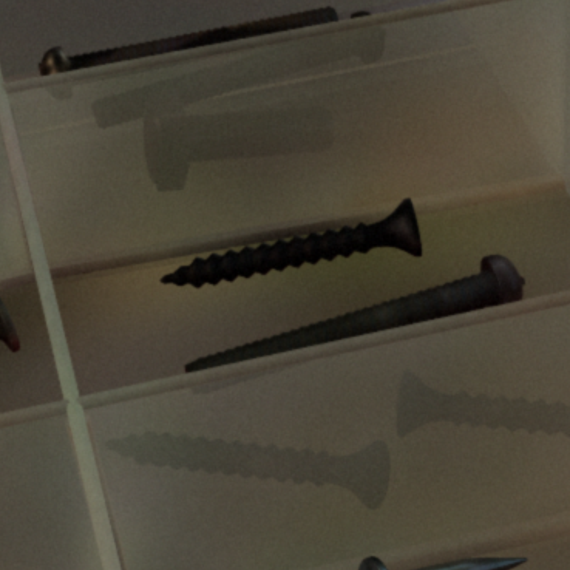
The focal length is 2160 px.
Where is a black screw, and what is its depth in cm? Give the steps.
Position in the image: (281, 254)
Endpoints: (195, 259), (418, 226)
Apparent size = √((418 - 195)² + (259 - 226)²) = 225 px
True size ≈ 2.3 cm
Depth = focal length · true size / apparent size = 2160 · 2.3 / 225 = 22.1 cm
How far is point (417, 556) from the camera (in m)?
0.188
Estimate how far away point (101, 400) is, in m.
0.171
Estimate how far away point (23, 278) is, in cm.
22.7
